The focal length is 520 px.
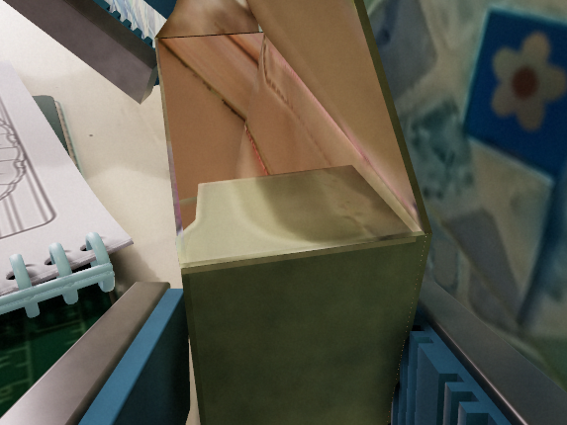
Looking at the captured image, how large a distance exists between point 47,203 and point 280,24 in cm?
11.0

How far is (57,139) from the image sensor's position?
202 millimetres

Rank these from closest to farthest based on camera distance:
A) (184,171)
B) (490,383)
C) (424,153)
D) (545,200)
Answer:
(490,383) < (545,200) < (424,153) < (184,171)

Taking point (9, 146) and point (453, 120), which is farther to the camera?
point (9, 146)

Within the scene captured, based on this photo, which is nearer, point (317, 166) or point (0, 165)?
point (317, 166)

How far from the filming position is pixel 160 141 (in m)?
0.22

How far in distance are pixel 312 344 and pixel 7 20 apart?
40.1cm

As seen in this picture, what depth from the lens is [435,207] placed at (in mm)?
107

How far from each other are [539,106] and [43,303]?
0.397ft

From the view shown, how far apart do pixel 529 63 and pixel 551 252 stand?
0.098 ft

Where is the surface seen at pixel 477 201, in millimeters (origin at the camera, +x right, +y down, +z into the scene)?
(36, -2, 96)

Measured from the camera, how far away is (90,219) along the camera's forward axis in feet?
0.49

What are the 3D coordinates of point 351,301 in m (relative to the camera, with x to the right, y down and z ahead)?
(0.008, 0.011, 0.064)

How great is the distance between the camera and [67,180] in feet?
0.57

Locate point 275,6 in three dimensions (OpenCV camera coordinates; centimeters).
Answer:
(-0.1, -3.2, 8.1)

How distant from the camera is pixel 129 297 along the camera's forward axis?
77mm

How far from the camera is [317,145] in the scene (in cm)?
10.0

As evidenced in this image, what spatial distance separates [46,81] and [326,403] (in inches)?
10.21

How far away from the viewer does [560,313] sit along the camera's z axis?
0.08m

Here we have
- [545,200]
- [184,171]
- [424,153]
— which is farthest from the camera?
[184,171]

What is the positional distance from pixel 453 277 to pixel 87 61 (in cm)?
13.3

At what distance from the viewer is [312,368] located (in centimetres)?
6.9
